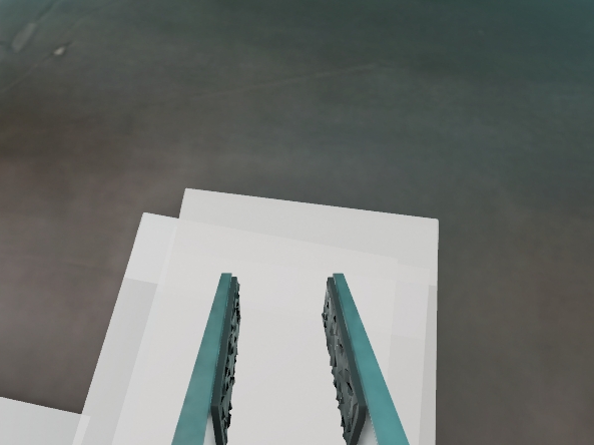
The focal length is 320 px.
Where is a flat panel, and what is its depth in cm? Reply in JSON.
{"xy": [103, 414], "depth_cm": 15.1}
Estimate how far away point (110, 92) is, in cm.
20.5
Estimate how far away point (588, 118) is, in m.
0.200
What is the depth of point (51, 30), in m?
0.219
